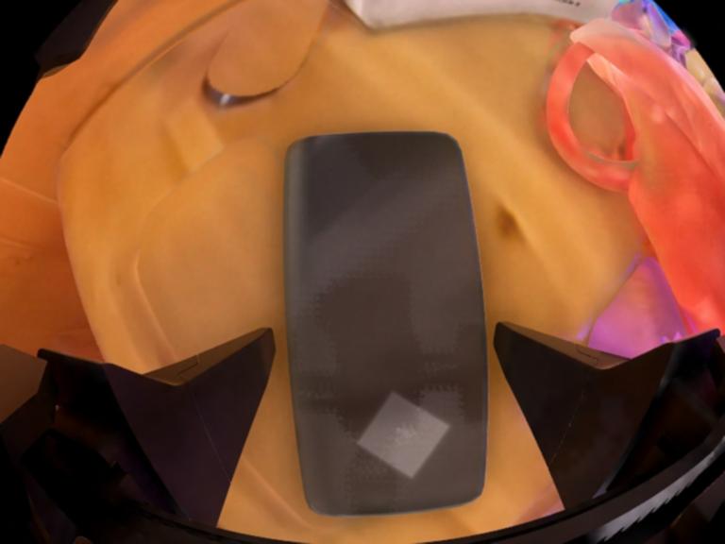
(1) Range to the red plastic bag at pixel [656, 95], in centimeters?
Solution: 7.9 cm
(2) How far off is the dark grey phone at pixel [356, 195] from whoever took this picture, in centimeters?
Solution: 11.2 cm
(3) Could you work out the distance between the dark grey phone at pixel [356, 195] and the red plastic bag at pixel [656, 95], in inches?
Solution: 6.4 in
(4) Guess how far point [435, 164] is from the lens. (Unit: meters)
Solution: 0.114 m
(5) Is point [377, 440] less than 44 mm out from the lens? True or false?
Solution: false
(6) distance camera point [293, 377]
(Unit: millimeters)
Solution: 104 mm
